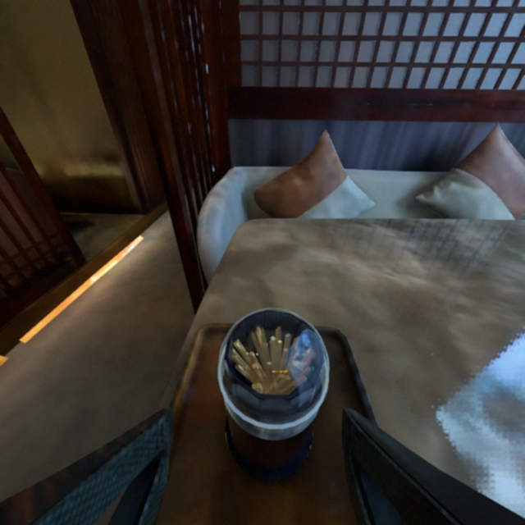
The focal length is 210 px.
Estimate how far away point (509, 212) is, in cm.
88.9
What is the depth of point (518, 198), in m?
0.876
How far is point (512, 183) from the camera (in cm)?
85.7
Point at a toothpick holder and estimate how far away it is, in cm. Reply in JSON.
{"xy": [263, 467], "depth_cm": 9.4}
